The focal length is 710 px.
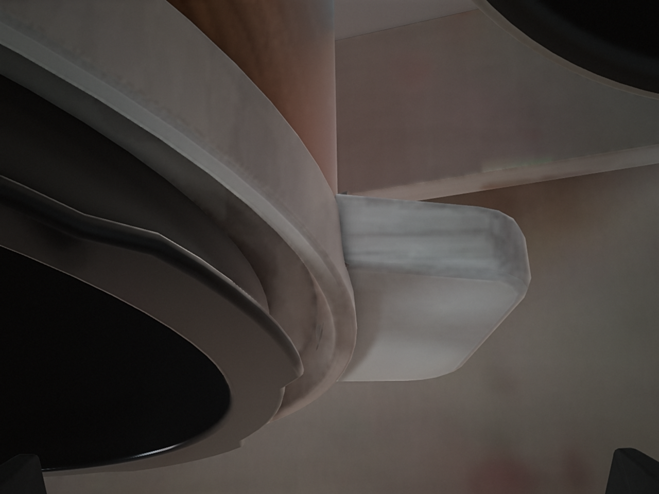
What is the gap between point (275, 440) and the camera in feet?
1.06

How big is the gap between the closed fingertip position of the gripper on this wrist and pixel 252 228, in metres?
0.04

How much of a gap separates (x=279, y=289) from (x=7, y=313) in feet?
0.53

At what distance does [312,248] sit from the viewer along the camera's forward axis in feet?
0.33

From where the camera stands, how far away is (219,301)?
0.10 m

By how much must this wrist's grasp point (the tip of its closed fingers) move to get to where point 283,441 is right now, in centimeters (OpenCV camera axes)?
(-2.0, 5.1, 21.0)

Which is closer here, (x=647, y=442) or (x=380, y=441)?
(x=647, y=442)

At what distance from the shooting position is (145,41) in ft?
0.24

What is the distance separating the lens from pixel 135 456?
21.1cm

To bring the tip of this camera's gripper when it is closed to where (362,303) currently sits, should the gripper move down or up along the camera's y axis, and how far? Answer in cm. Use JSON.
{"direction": "up", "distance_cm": 2.6}

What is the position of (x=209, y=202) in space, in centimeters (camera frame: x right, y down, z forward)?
(-1.8, -0.7, 10.6)

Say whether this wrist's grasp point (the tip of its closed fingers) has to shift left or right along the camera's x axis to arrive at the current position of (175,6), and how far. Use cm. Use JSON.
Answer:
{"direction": "left", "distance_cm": 1.8}

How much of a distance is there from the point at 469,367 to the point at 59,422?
0.557ft

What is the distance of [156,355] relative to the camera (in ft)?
0.72

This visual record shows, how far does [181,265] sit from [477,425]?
24.0 cm

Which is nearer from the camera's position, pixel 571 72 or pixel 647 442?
pixel 647 442

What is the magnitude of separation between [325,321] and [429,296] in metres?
0.02

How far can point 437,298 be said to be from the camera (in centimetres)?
13.3

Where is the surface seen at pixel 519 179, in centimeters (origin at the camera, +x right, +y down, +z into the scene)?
(8.3, -3.0, 31.2)

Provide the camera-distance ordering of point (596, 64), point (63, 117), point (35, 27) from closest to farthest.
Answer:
point (35, 27) → point (63, 117) → point (596, 64)

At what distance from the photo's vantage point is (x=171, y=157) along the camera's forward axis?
95 millimetres

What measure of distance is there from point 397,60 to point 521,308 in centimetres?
13.2

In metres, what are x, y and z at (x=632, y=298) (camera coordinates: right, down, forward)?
(0.130, 0.022, 0.304)

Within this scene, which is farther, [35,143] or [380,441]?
[380,441]

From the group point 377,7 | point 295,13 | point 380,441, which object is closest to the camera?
point 295,13

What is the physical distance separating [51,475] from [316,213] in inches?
6.98

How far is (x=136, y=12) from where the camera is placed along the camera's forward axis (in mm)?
75
